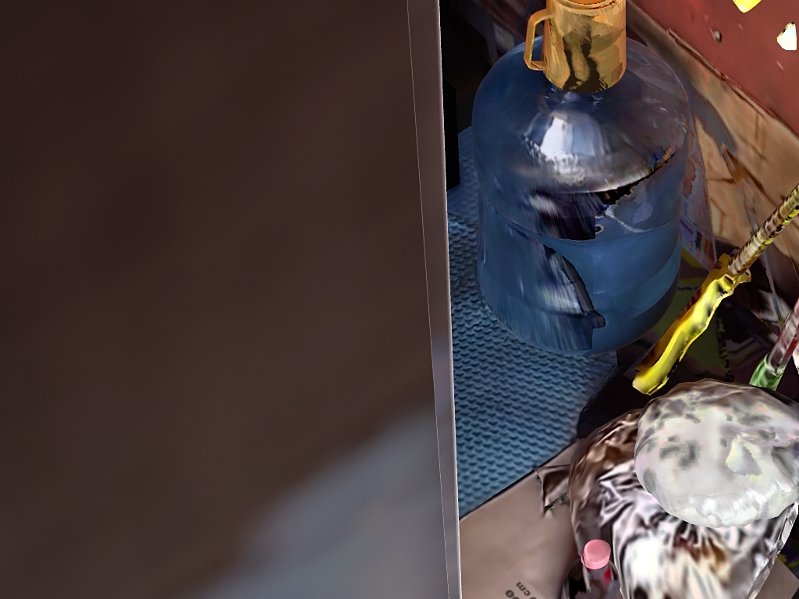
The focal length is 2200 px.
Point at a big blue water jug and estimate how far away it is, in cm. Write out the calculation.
Position in the image: (572, 237)
Edges: (477, 201), (681, 193)
Size in the image = sqrt((681 - 477)**2 + (201 - 193)**2) = 204 px
Physical size ~ 25.1 cm
Depth = focal length * physical size / size in the image = 2200 * 25.1 / 204 = 270.7 cm
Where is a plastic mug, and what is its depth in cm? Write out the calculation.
Position in the image: (578, 52)
Edges: (524, 46), (625, 46)
Size in the image = 625 - 524 = 101 px
Physical size ~ 11.8 cm
Depth = focal length * physical size / size in the image = 2200 * 11.8 / 101 = 257.0 cm
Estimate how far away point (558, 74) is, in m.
2.561
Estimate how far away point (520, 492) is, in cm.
271.1
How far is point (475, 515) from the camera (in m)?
2.692
